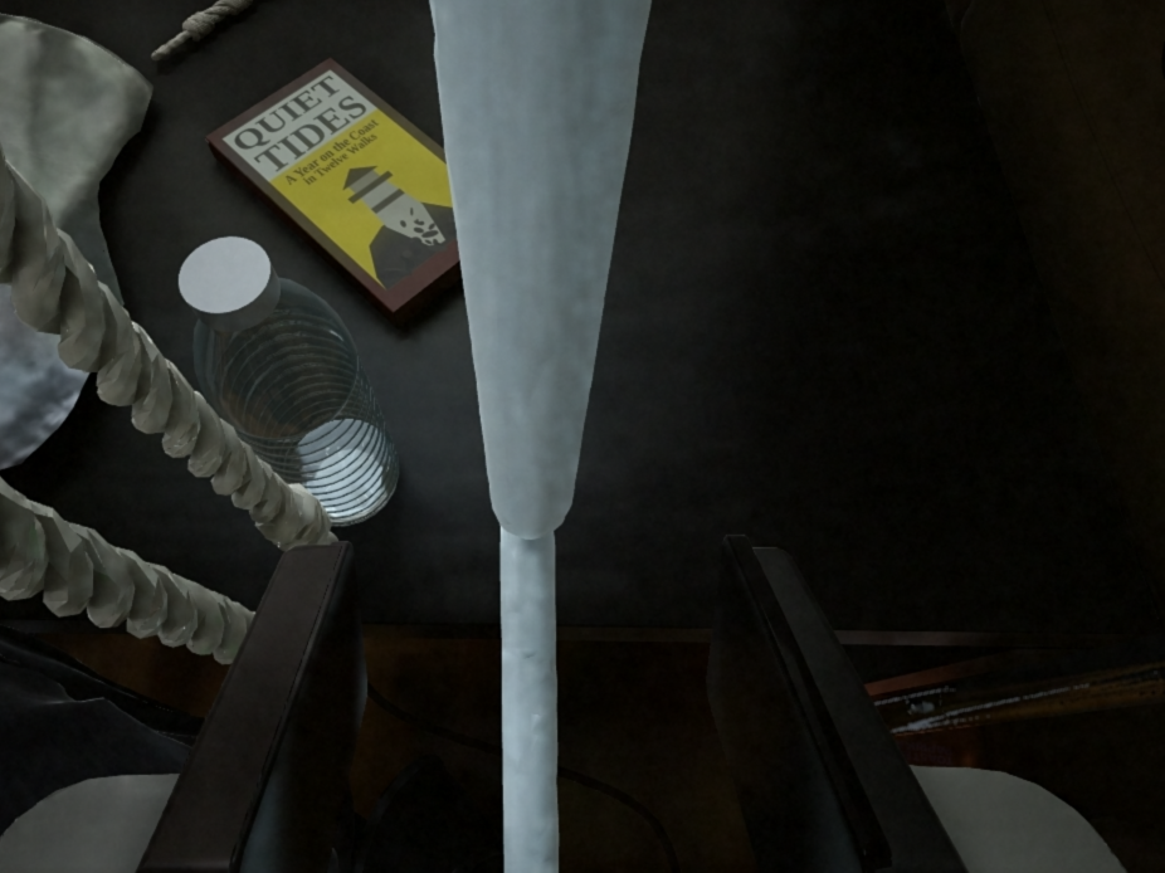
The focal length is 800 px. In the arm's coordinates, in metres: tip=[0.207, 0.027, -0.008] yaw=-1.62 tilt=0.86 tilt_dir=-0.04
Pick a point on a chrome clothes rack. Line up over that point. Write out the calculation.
Chrome clothes rack: pixel (1139, 676)
Spot straight below the gripper: (535, 625)
Error right in the image ≈ 0.231 m
Error up in the image ≈ 0.018 m (measured parallel to the ground, though from here the point appears below the landing spot)
Image right, in the arm's axes = (cos(yaw), sin(yaw)) = (cos(-1.62), sin(-1.62)) = (-0.049, -0.999)
Image up, in the arm's axes = (-sin(yaw), cos(yaw)) = (0.999, -0.049)
Move = error right × image right + error up × image up = 0.231 × (-0.049, -0.999) + 0.018 × (0.999, -0.049) = (0.007, -0.232) m
Target = tip + move = (0.207, 0.027) + (0.007, -0.232) = (0.214, -0.205) m
Length of the move = √(0.007² + (-0.232)²) = 0.232 m
Lined up before the move (within 0.02 m)? 0.232 ≥ 0.02, so no
